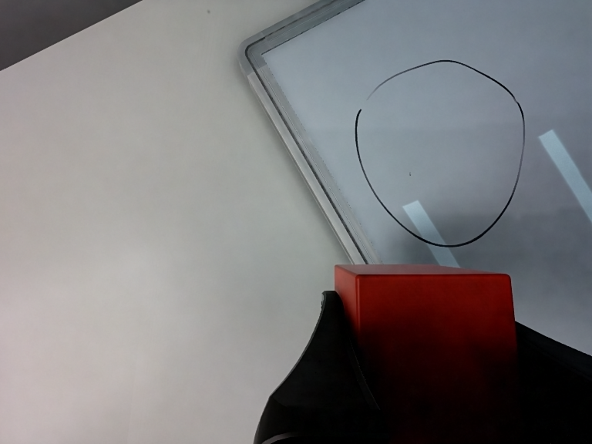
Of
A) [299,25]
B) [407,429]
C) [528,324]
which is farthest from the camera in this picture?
[299,25]

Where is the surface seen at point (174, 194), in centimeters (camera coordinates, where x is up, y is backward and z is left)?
(2.1, -19.5, 9.5)

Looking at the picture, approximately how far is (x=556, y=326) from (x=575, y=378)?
0.154 metres

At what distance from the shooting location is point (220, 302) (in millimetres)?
188

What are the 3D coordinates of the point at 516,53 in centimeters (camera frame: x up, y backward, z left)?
(12.5, -18.6, -16.4)

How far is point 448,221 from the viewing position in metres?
0.176

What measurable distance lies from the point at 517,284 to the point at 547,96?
13.8cm

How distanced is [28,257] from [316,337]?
0.786 feet

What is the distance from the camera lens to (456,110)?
0.599 feet

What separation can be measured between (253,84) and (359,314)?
7.05 inches

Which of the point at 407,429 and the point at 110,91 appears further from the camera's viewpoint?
the point at 110,91

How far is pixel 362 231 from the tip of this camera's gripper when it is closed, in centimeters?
6.9

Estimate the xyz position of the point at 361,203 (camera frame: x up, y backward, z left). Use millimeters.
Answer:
(14, -179, -47)

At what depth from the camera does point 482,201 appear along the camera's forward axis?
0.578 ft

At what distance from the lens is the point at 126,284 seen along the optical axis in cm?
18.9

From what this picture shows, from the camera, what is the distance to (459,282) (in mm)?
78

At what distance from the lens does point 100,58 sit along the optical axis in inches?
8.02

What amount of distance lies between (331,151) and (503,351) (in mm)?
145

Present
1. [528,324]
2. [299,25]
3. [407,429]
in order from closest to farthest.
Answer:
[407,429] < [528,324] < [299,25]

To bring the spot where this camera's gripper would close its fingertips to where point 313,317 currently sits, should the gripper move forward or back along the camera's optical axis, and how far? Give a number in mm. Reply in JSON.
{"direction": "forward", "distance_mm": 70}

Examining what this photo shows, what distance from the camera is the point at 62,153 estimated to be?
198mm

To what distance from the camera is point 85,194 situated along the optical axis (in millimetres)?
195

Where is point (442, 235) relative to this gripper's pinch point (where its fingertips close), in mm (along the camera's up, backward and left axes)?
(31, -58, -59)

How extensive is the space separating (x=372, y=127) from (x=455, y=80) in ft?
0.233

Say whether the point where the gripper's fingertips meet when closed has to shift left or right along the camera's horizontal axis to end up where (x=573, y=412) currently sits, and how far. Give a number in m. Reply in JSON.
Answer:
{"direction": "right", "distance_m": 0.025}

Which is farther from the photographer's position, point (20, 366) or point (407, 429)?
point (20, 366)

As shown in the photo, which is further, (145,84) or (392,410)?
(145,84)
